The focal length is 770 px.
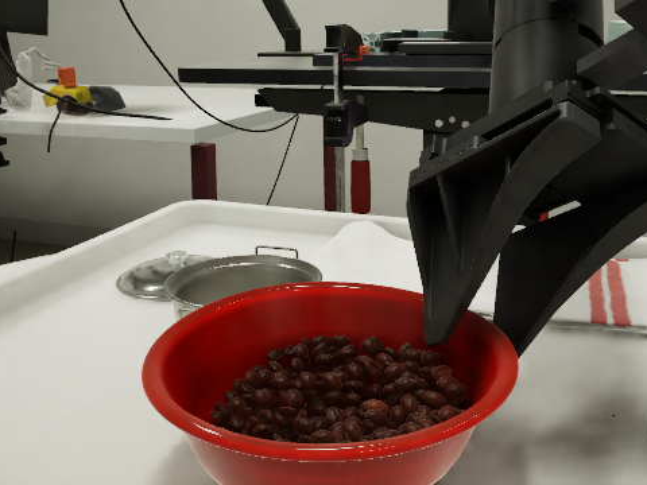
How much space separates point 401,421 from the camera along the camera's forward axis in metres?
0.339

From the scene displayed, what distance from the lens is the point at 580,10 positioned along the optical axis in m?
0.379

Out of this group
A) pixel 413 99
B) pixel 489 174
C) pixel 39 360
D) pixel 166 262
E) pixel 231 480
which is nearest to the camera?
pixel 231 480

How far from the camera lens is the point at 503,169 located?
34.9 cm

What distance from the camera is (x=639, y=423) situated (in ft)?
1.248

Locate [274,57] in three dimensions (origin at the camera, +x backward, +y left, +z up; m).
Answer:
(-1.078, 0.069, 0.260)

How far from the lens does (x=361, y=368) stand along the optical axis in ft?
1.275

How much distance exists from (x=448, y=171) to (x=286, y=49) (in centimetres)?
79.9

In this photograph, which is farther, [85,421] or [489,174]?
[85,421]

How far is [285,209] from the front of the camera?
0.714 m

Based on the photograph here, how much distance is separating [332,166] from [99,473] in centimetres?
185.6

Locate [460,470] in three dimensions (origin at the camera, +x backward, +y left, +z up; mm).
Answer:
(-348, -62, -104)

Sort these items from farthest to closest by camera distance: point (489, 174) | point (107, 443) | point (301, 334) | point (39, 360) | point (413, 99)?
point (413, 99) > point (39, 360) > point (301, 334) > point (107, 443) > point (489, 174)

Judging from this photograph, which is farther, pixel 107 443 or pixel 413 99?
pixel 413 99

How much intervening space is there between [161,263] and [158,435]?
236mm

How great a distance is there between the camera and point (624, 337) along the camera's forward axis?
47.9 cm

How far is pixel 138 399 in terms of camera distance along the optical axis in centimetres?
42.2

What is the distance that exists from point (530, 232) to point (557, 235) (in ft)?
0.068

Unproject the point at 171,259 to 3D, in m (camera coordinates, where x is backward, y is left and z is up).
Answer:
(-0.589, 0.116, -0.013)

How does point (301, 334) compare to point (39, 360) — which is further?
point (39, 360)

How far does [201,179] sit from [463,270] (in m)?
1.226

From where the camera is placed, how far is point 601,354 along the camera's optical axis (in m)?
0.456

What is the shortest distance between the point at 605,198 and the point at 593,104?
0.055 meters
